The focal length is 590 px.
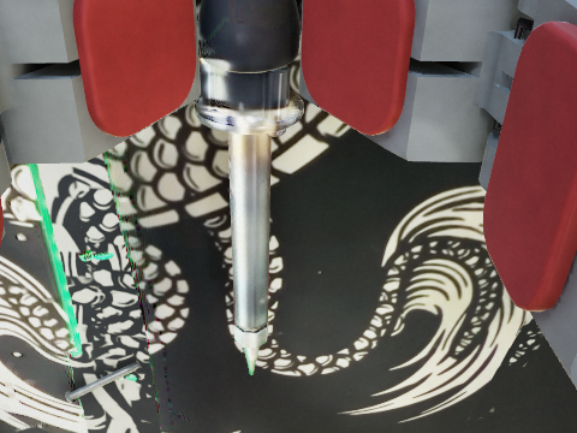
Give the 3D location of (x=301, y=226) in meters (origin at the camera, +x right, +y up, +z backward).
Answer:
(0.004, -0.003, -0.184)

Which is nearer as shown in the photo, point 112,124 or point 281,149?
point 112,124

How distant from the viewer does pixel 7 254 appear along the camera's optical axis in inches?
7.35

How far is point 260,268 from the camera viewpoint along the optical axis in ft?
0.544

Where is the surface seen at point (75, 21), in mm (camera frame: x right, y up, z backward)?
(-34, 31, -93)

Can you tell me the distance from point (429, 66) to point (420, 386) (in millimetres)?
161

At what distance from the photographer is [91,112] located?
10.2 centimetres

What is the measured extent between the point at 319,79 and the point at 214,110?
30mm

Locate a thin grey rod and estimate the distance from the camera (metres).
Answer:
(71, 398), 0.227 metres

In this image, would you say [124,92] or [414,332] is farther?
[414,332]

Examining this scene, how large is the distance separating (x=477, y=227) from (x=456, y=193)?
0.016 meters

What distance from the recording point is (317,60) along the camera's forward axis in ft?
0.393

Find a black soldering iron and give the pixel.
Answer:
[228, 49]

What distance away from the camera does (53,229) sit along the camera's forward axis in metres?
0.181

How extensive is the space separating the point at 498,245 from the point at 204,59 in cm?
7.9

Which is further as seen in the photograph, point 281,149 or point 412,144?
point 281,149

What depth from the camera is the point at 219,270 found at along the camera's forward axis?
7.62 inches

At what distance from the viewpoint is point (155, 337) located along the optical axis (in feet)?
0.698

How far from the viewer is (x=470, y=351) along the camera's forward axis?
22.2 cm
